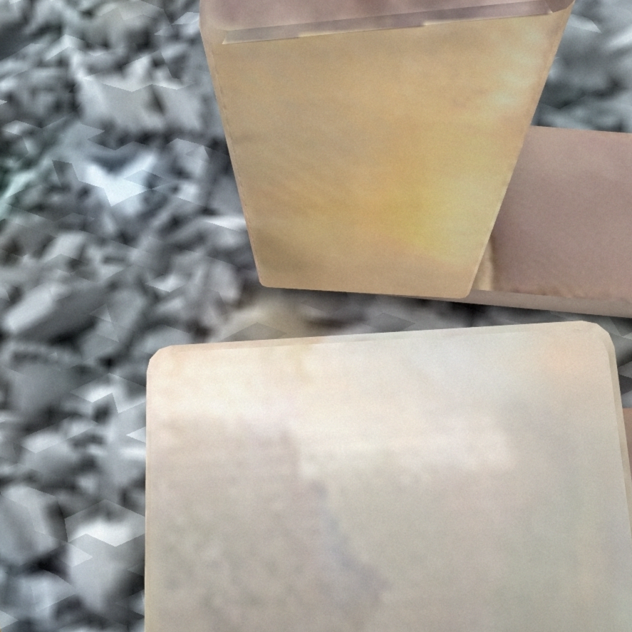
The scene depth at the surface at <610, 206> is 0.17 meters.
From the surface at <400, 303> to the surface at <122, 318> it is 0.09 meters.
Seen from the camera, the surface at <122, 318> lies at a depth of 0.20 meters.
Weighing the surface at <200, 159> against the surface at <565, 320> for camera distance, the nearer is the surface at <565, 320>.
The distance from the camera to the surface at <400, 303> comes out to 0.19 meters.
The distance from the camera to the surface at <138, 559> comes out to 0.19 meters.
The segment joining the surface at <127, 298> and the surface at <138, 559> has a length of 0.08 meters.
